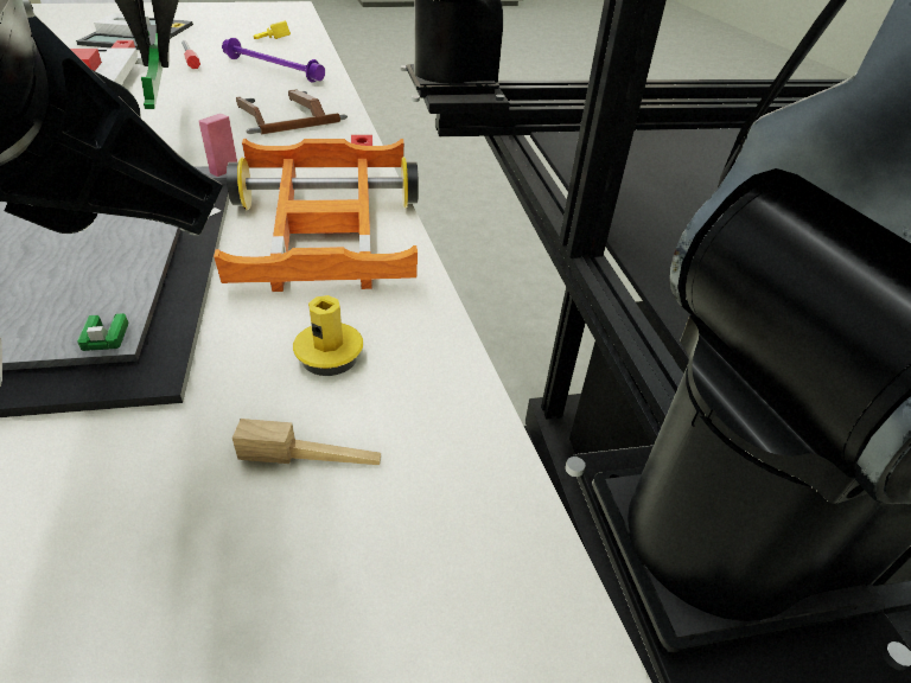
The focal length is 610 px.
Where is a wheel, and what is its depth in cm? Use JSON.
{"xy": [335, 356], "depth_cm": 37.6}
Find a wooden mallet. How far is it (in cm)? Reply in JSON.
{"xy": [249, 434], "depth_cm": 31.8}
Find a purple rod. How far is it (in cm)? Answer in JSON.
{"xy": [312, 69], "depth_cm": 77.1}
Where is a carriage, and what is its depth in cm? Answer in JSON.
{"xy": [330, 148], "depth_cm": 53.3}
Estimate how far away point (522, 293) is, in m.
1.749
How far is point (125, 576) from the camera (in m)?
0.276
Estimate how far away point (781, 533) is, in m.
0.193
